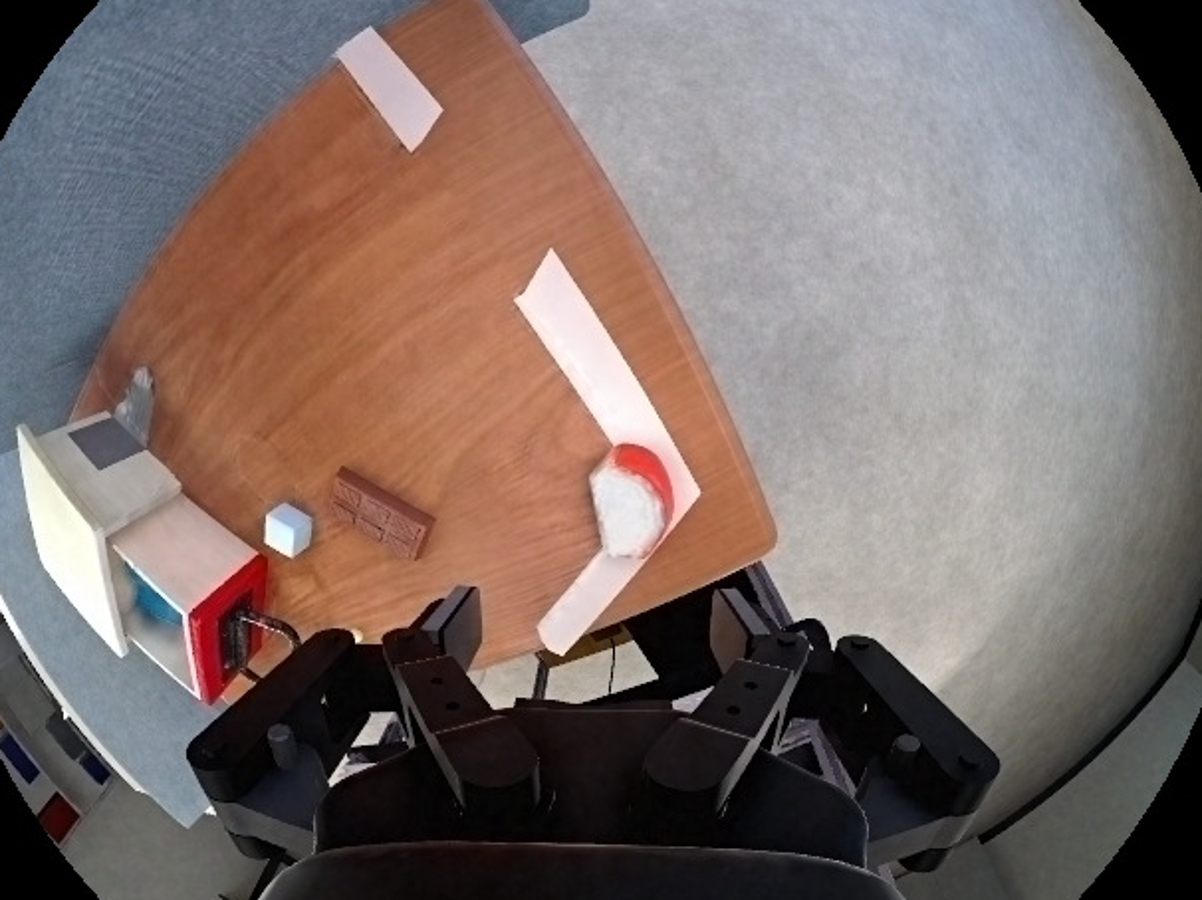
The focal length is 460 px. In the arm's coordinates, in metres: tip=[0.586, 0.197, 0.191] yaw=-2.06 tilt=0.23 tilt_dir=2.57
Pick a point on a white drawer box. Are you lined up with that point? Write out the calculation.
White drawer box: at (74, 460)
Going straight down, the gripper lands at: (601, 498)
Offset right in the image ≈ -0.403 m
Offset up in the image ≈ 0.033 m
Image right, in the arm's axes = (cos(yaw), sin(yaw)) = (cos(-2.06), sin(-2.06)) = (-0.470, -0.883)
Image up, in the arm's axes = (-sin(yaw), cos(yaw)) = (0.883, -0.470)
Move = offset right × image right + offset up × image up = -0.403 × (-0.470, -0.883) + 0.033 × (0.883, -0.470) = (0.219, 0.340) m
Target = tip + move = (0.586, 0.197) + (0.219, 0.340) = (0.805, 0.537) m
Length of the move = √(0.219² + 0.340²) = 0.404 m
Lined up (within 0.02 m)? 0.404 ≥ 0.02, so no
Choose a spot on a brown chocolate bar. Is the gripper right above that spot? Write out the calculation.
Brown chocolate bar: at (399, 532)
Going straight down, the gripper lands at: (601, 498)
Offset right in the image ≈ -0.117 m
Offset up in the image ≈ -0.024 m
Image right, in the arm's axes = (cos(yaw), sin(yaw)) = (cos(-2.06), sin(-2.06)) = (-0.470, -0.883)
Image up, in the arm's axes = (-sin(yaw), cos(yaw)) = (0.883, -0.470)
Move = offset right × image right + offset up × image up = -0.117 × (-0.470, -0.883) + (-0.024) × (0.883, -0.470) = (0.034, 0.115) m
Target = tip + move = (0.586, 0.197) + (0.034, 0.115) = (0.620, 0.312) m
Length of the move = √(0.034² + 0.115²) = 0.120 m
Lined up (within 0.02 m)? 0.120 ≥ 0.02, so no
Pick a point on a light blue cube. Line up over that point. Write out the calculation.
Light blue cube: at (280, 534)
Going straight down, the gripper lands at: (601, 498)
Offset right in the image ≈ -0.204 m
Offset up in the image ≈ -0.028 m
Image right, in the arm's axes = (cos(yaw), sin(yaw)) = (cos(-2.06), sin(-2.06)) = (-0.470, -0.883)
Image up, in the arm's axes = (-sin(yaw), cos(yaw)) = (0.883, -0.470)
Move = offset right × image right + offset up × image up = -0.204 × (-0.470, -0.883) + (-0.028) × (0.883, -0.470) = (0.071, 0.193) m
Target = tip + move = (0.586, 0.197) + (0.071, 0.193) = (0.657, 0.390) m
Length of the move = √(0.071² + 0.193²) = 0.206 m
Lined up before moving (within 0.02 m)? 0.206 ≥ 0.02, so no
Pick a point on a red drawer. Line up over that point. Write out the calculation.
Red drawer: at (175, 546)
Going straight down, the gripper lands at: (601, 498)
Offset right in the image ≈ -0.300 m
Offset up in the image ≈ -0.036 m
Image right, in the arm's axes = (cos(yaw), sin(yaw)) = (cos(-2.06), sin(-2.06)) = (-0.470, -0.883)
Image up, in the arm's axes = (-sin(yaw), cos(yaw)) = (0.883, -0.470)
Move = offset right × image right + offset up × image up = -0.300 × (-0.470, -0.883) + (-0.036) × (0.883, -0.470) = (0.109, 0.282) m
Target = tip + move = (0.586, 0.197) + (0.109, 0.282) = (0.695, 0.479) m
Length of the move = √(0.109² + 0.282²) = 0.302 m
Lined up before moving (within 0.02 m)? 0.302 ≥ 0.02, so no
